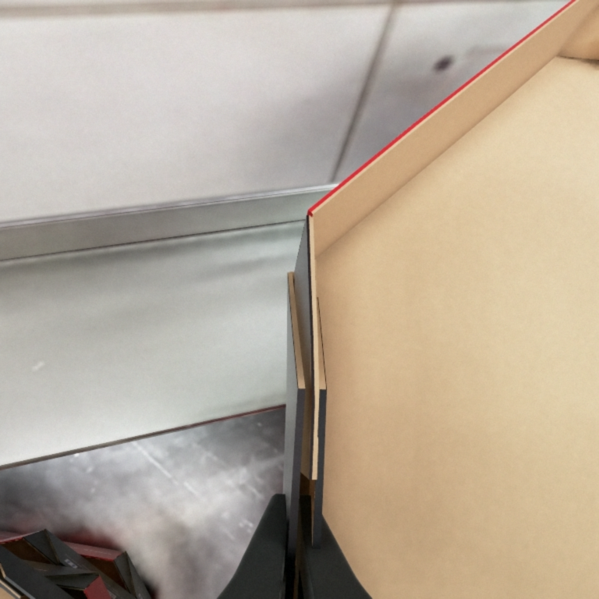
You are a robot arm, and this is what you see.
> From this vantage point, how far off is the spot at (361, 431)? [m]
0.116 m
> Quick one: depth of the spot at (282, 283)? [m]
0.363 m
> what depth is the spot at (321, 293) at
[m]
0.124 m
